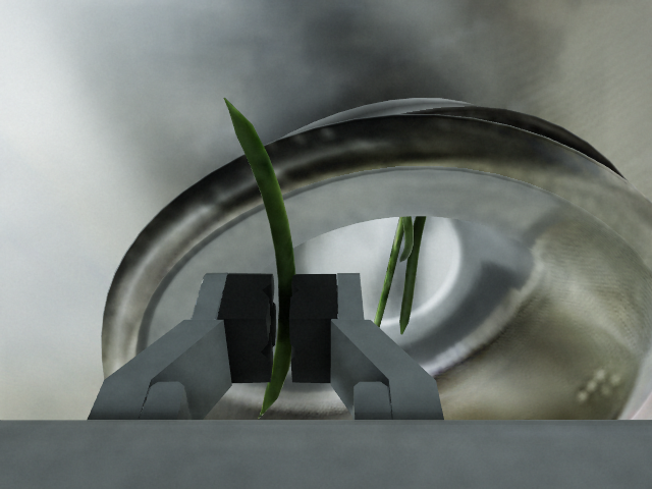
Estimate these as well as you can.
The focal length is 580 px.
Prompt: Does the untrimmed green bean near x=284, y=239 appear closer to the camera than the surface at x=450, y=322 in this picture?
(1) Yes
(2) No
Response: (1)

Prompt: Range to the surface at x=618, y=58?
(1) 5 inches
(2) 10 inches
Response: (2)

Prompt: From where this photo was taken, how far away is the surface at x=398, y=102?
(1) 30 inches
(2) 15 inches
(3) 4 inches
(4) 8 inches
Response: (4)

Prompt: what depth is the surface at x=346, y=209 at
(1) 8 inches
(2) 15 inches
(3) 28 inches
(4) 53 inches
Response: (1)

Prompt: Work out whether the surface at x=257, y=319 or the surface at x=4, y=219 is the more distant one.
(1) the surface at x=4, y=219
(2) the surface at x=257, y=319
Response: (1)

